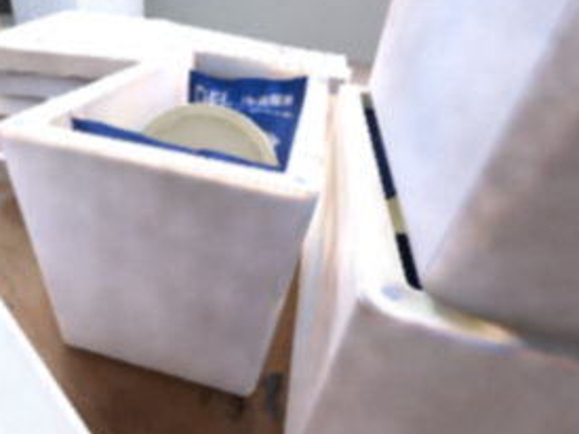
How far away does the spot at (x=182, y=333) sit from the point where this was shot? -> 197mm
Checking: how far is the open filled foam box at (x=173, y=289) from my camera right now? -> 178mm
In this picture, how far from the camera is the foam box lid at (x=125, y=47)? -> 309mm
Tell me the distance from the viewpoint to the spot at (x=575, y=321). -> 103mm
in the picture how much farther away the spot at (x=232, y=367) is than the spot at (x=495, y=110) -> 120mm
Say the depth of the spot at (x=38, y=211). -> 158mm
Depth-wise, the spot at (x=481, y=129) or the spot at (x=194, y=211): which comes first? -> the spot at (x=481, y=129)
